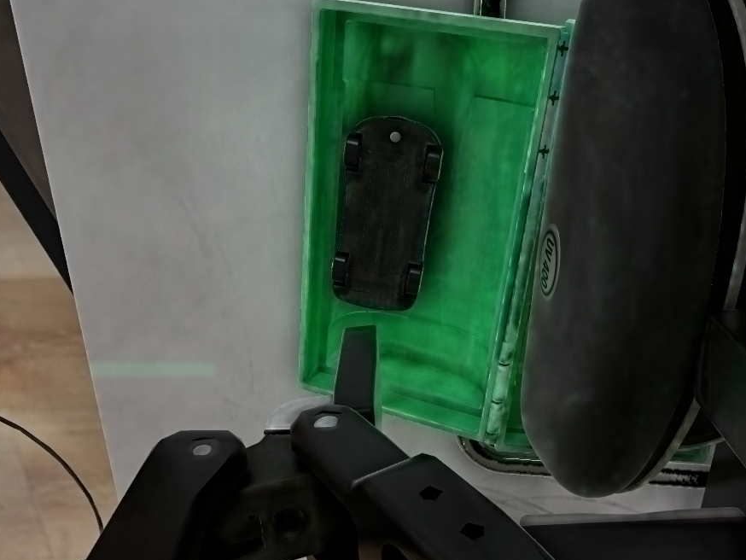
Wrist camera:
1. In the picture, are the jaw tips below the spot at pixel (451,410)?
No.
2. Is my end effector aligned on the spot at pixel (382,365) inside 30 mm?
no
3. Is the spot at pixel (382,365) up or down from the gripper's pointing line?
The gripper should go down.
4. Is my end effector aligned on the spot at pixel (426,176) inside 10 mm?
no
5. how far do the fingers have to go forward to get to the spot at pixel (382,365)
About 11.0 cm along the axis.
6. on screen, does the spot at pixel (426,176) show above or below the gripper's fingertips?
The spot at pixel (426,176) appears above the gripper's fingertips in the camera image.
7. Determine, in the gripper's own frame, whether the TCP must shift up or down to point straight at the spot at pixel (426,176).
The gripper should go up.
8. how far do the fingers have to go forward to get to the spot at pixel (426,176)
The spot at pixel (426,176) is 10.0 cm ahead.
